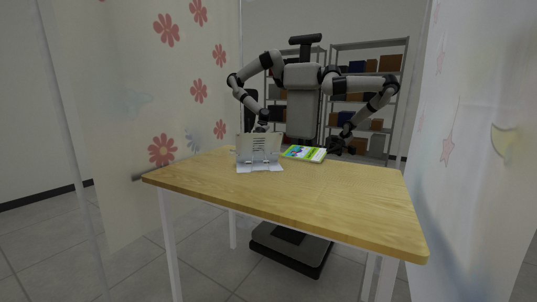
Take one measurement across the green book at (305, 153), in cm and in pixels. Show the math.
Real span ≈ 21.8 cm
Endpoints: (285, 150), (325, 156)
Span in the image = √((325 − 285)² + (156 − 150)²) = 40 px
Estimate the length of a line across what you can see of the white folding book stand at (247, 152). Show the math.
Real span ≈ 23.6 cm
Endpoints: (229, 153), (279, 152)
Span in the image = √((279 − 229)² + (153 − 152)²) = 50 px
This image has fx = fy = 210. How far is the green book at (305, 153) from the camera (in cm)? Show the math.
Distance from the camera = focal length × real span / span in the image = 210 × 21.8 / 40 = 114.5 cm
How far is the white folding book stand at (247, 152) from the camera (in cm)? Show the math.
Distance from the camera = focal length × real span / span in the image = 210 × 23.6 / 50 = 99.1 cm
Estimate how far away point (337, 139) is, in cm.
112.9
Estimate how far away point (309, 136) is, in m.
1.186
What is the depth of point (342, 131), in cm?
119.4
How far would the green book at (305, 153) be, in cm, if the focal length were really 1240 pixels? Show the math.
Distance from the camera = focal length × real span / span in the image = 1240 × 21.8 / 40 = 675.8 cm
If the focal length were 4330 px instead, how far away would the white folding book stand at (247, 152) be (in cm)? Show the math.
Distance from the camera = focal length × real span / span in the image = 4330 × 23.6 / 50 = 2043.8 cm
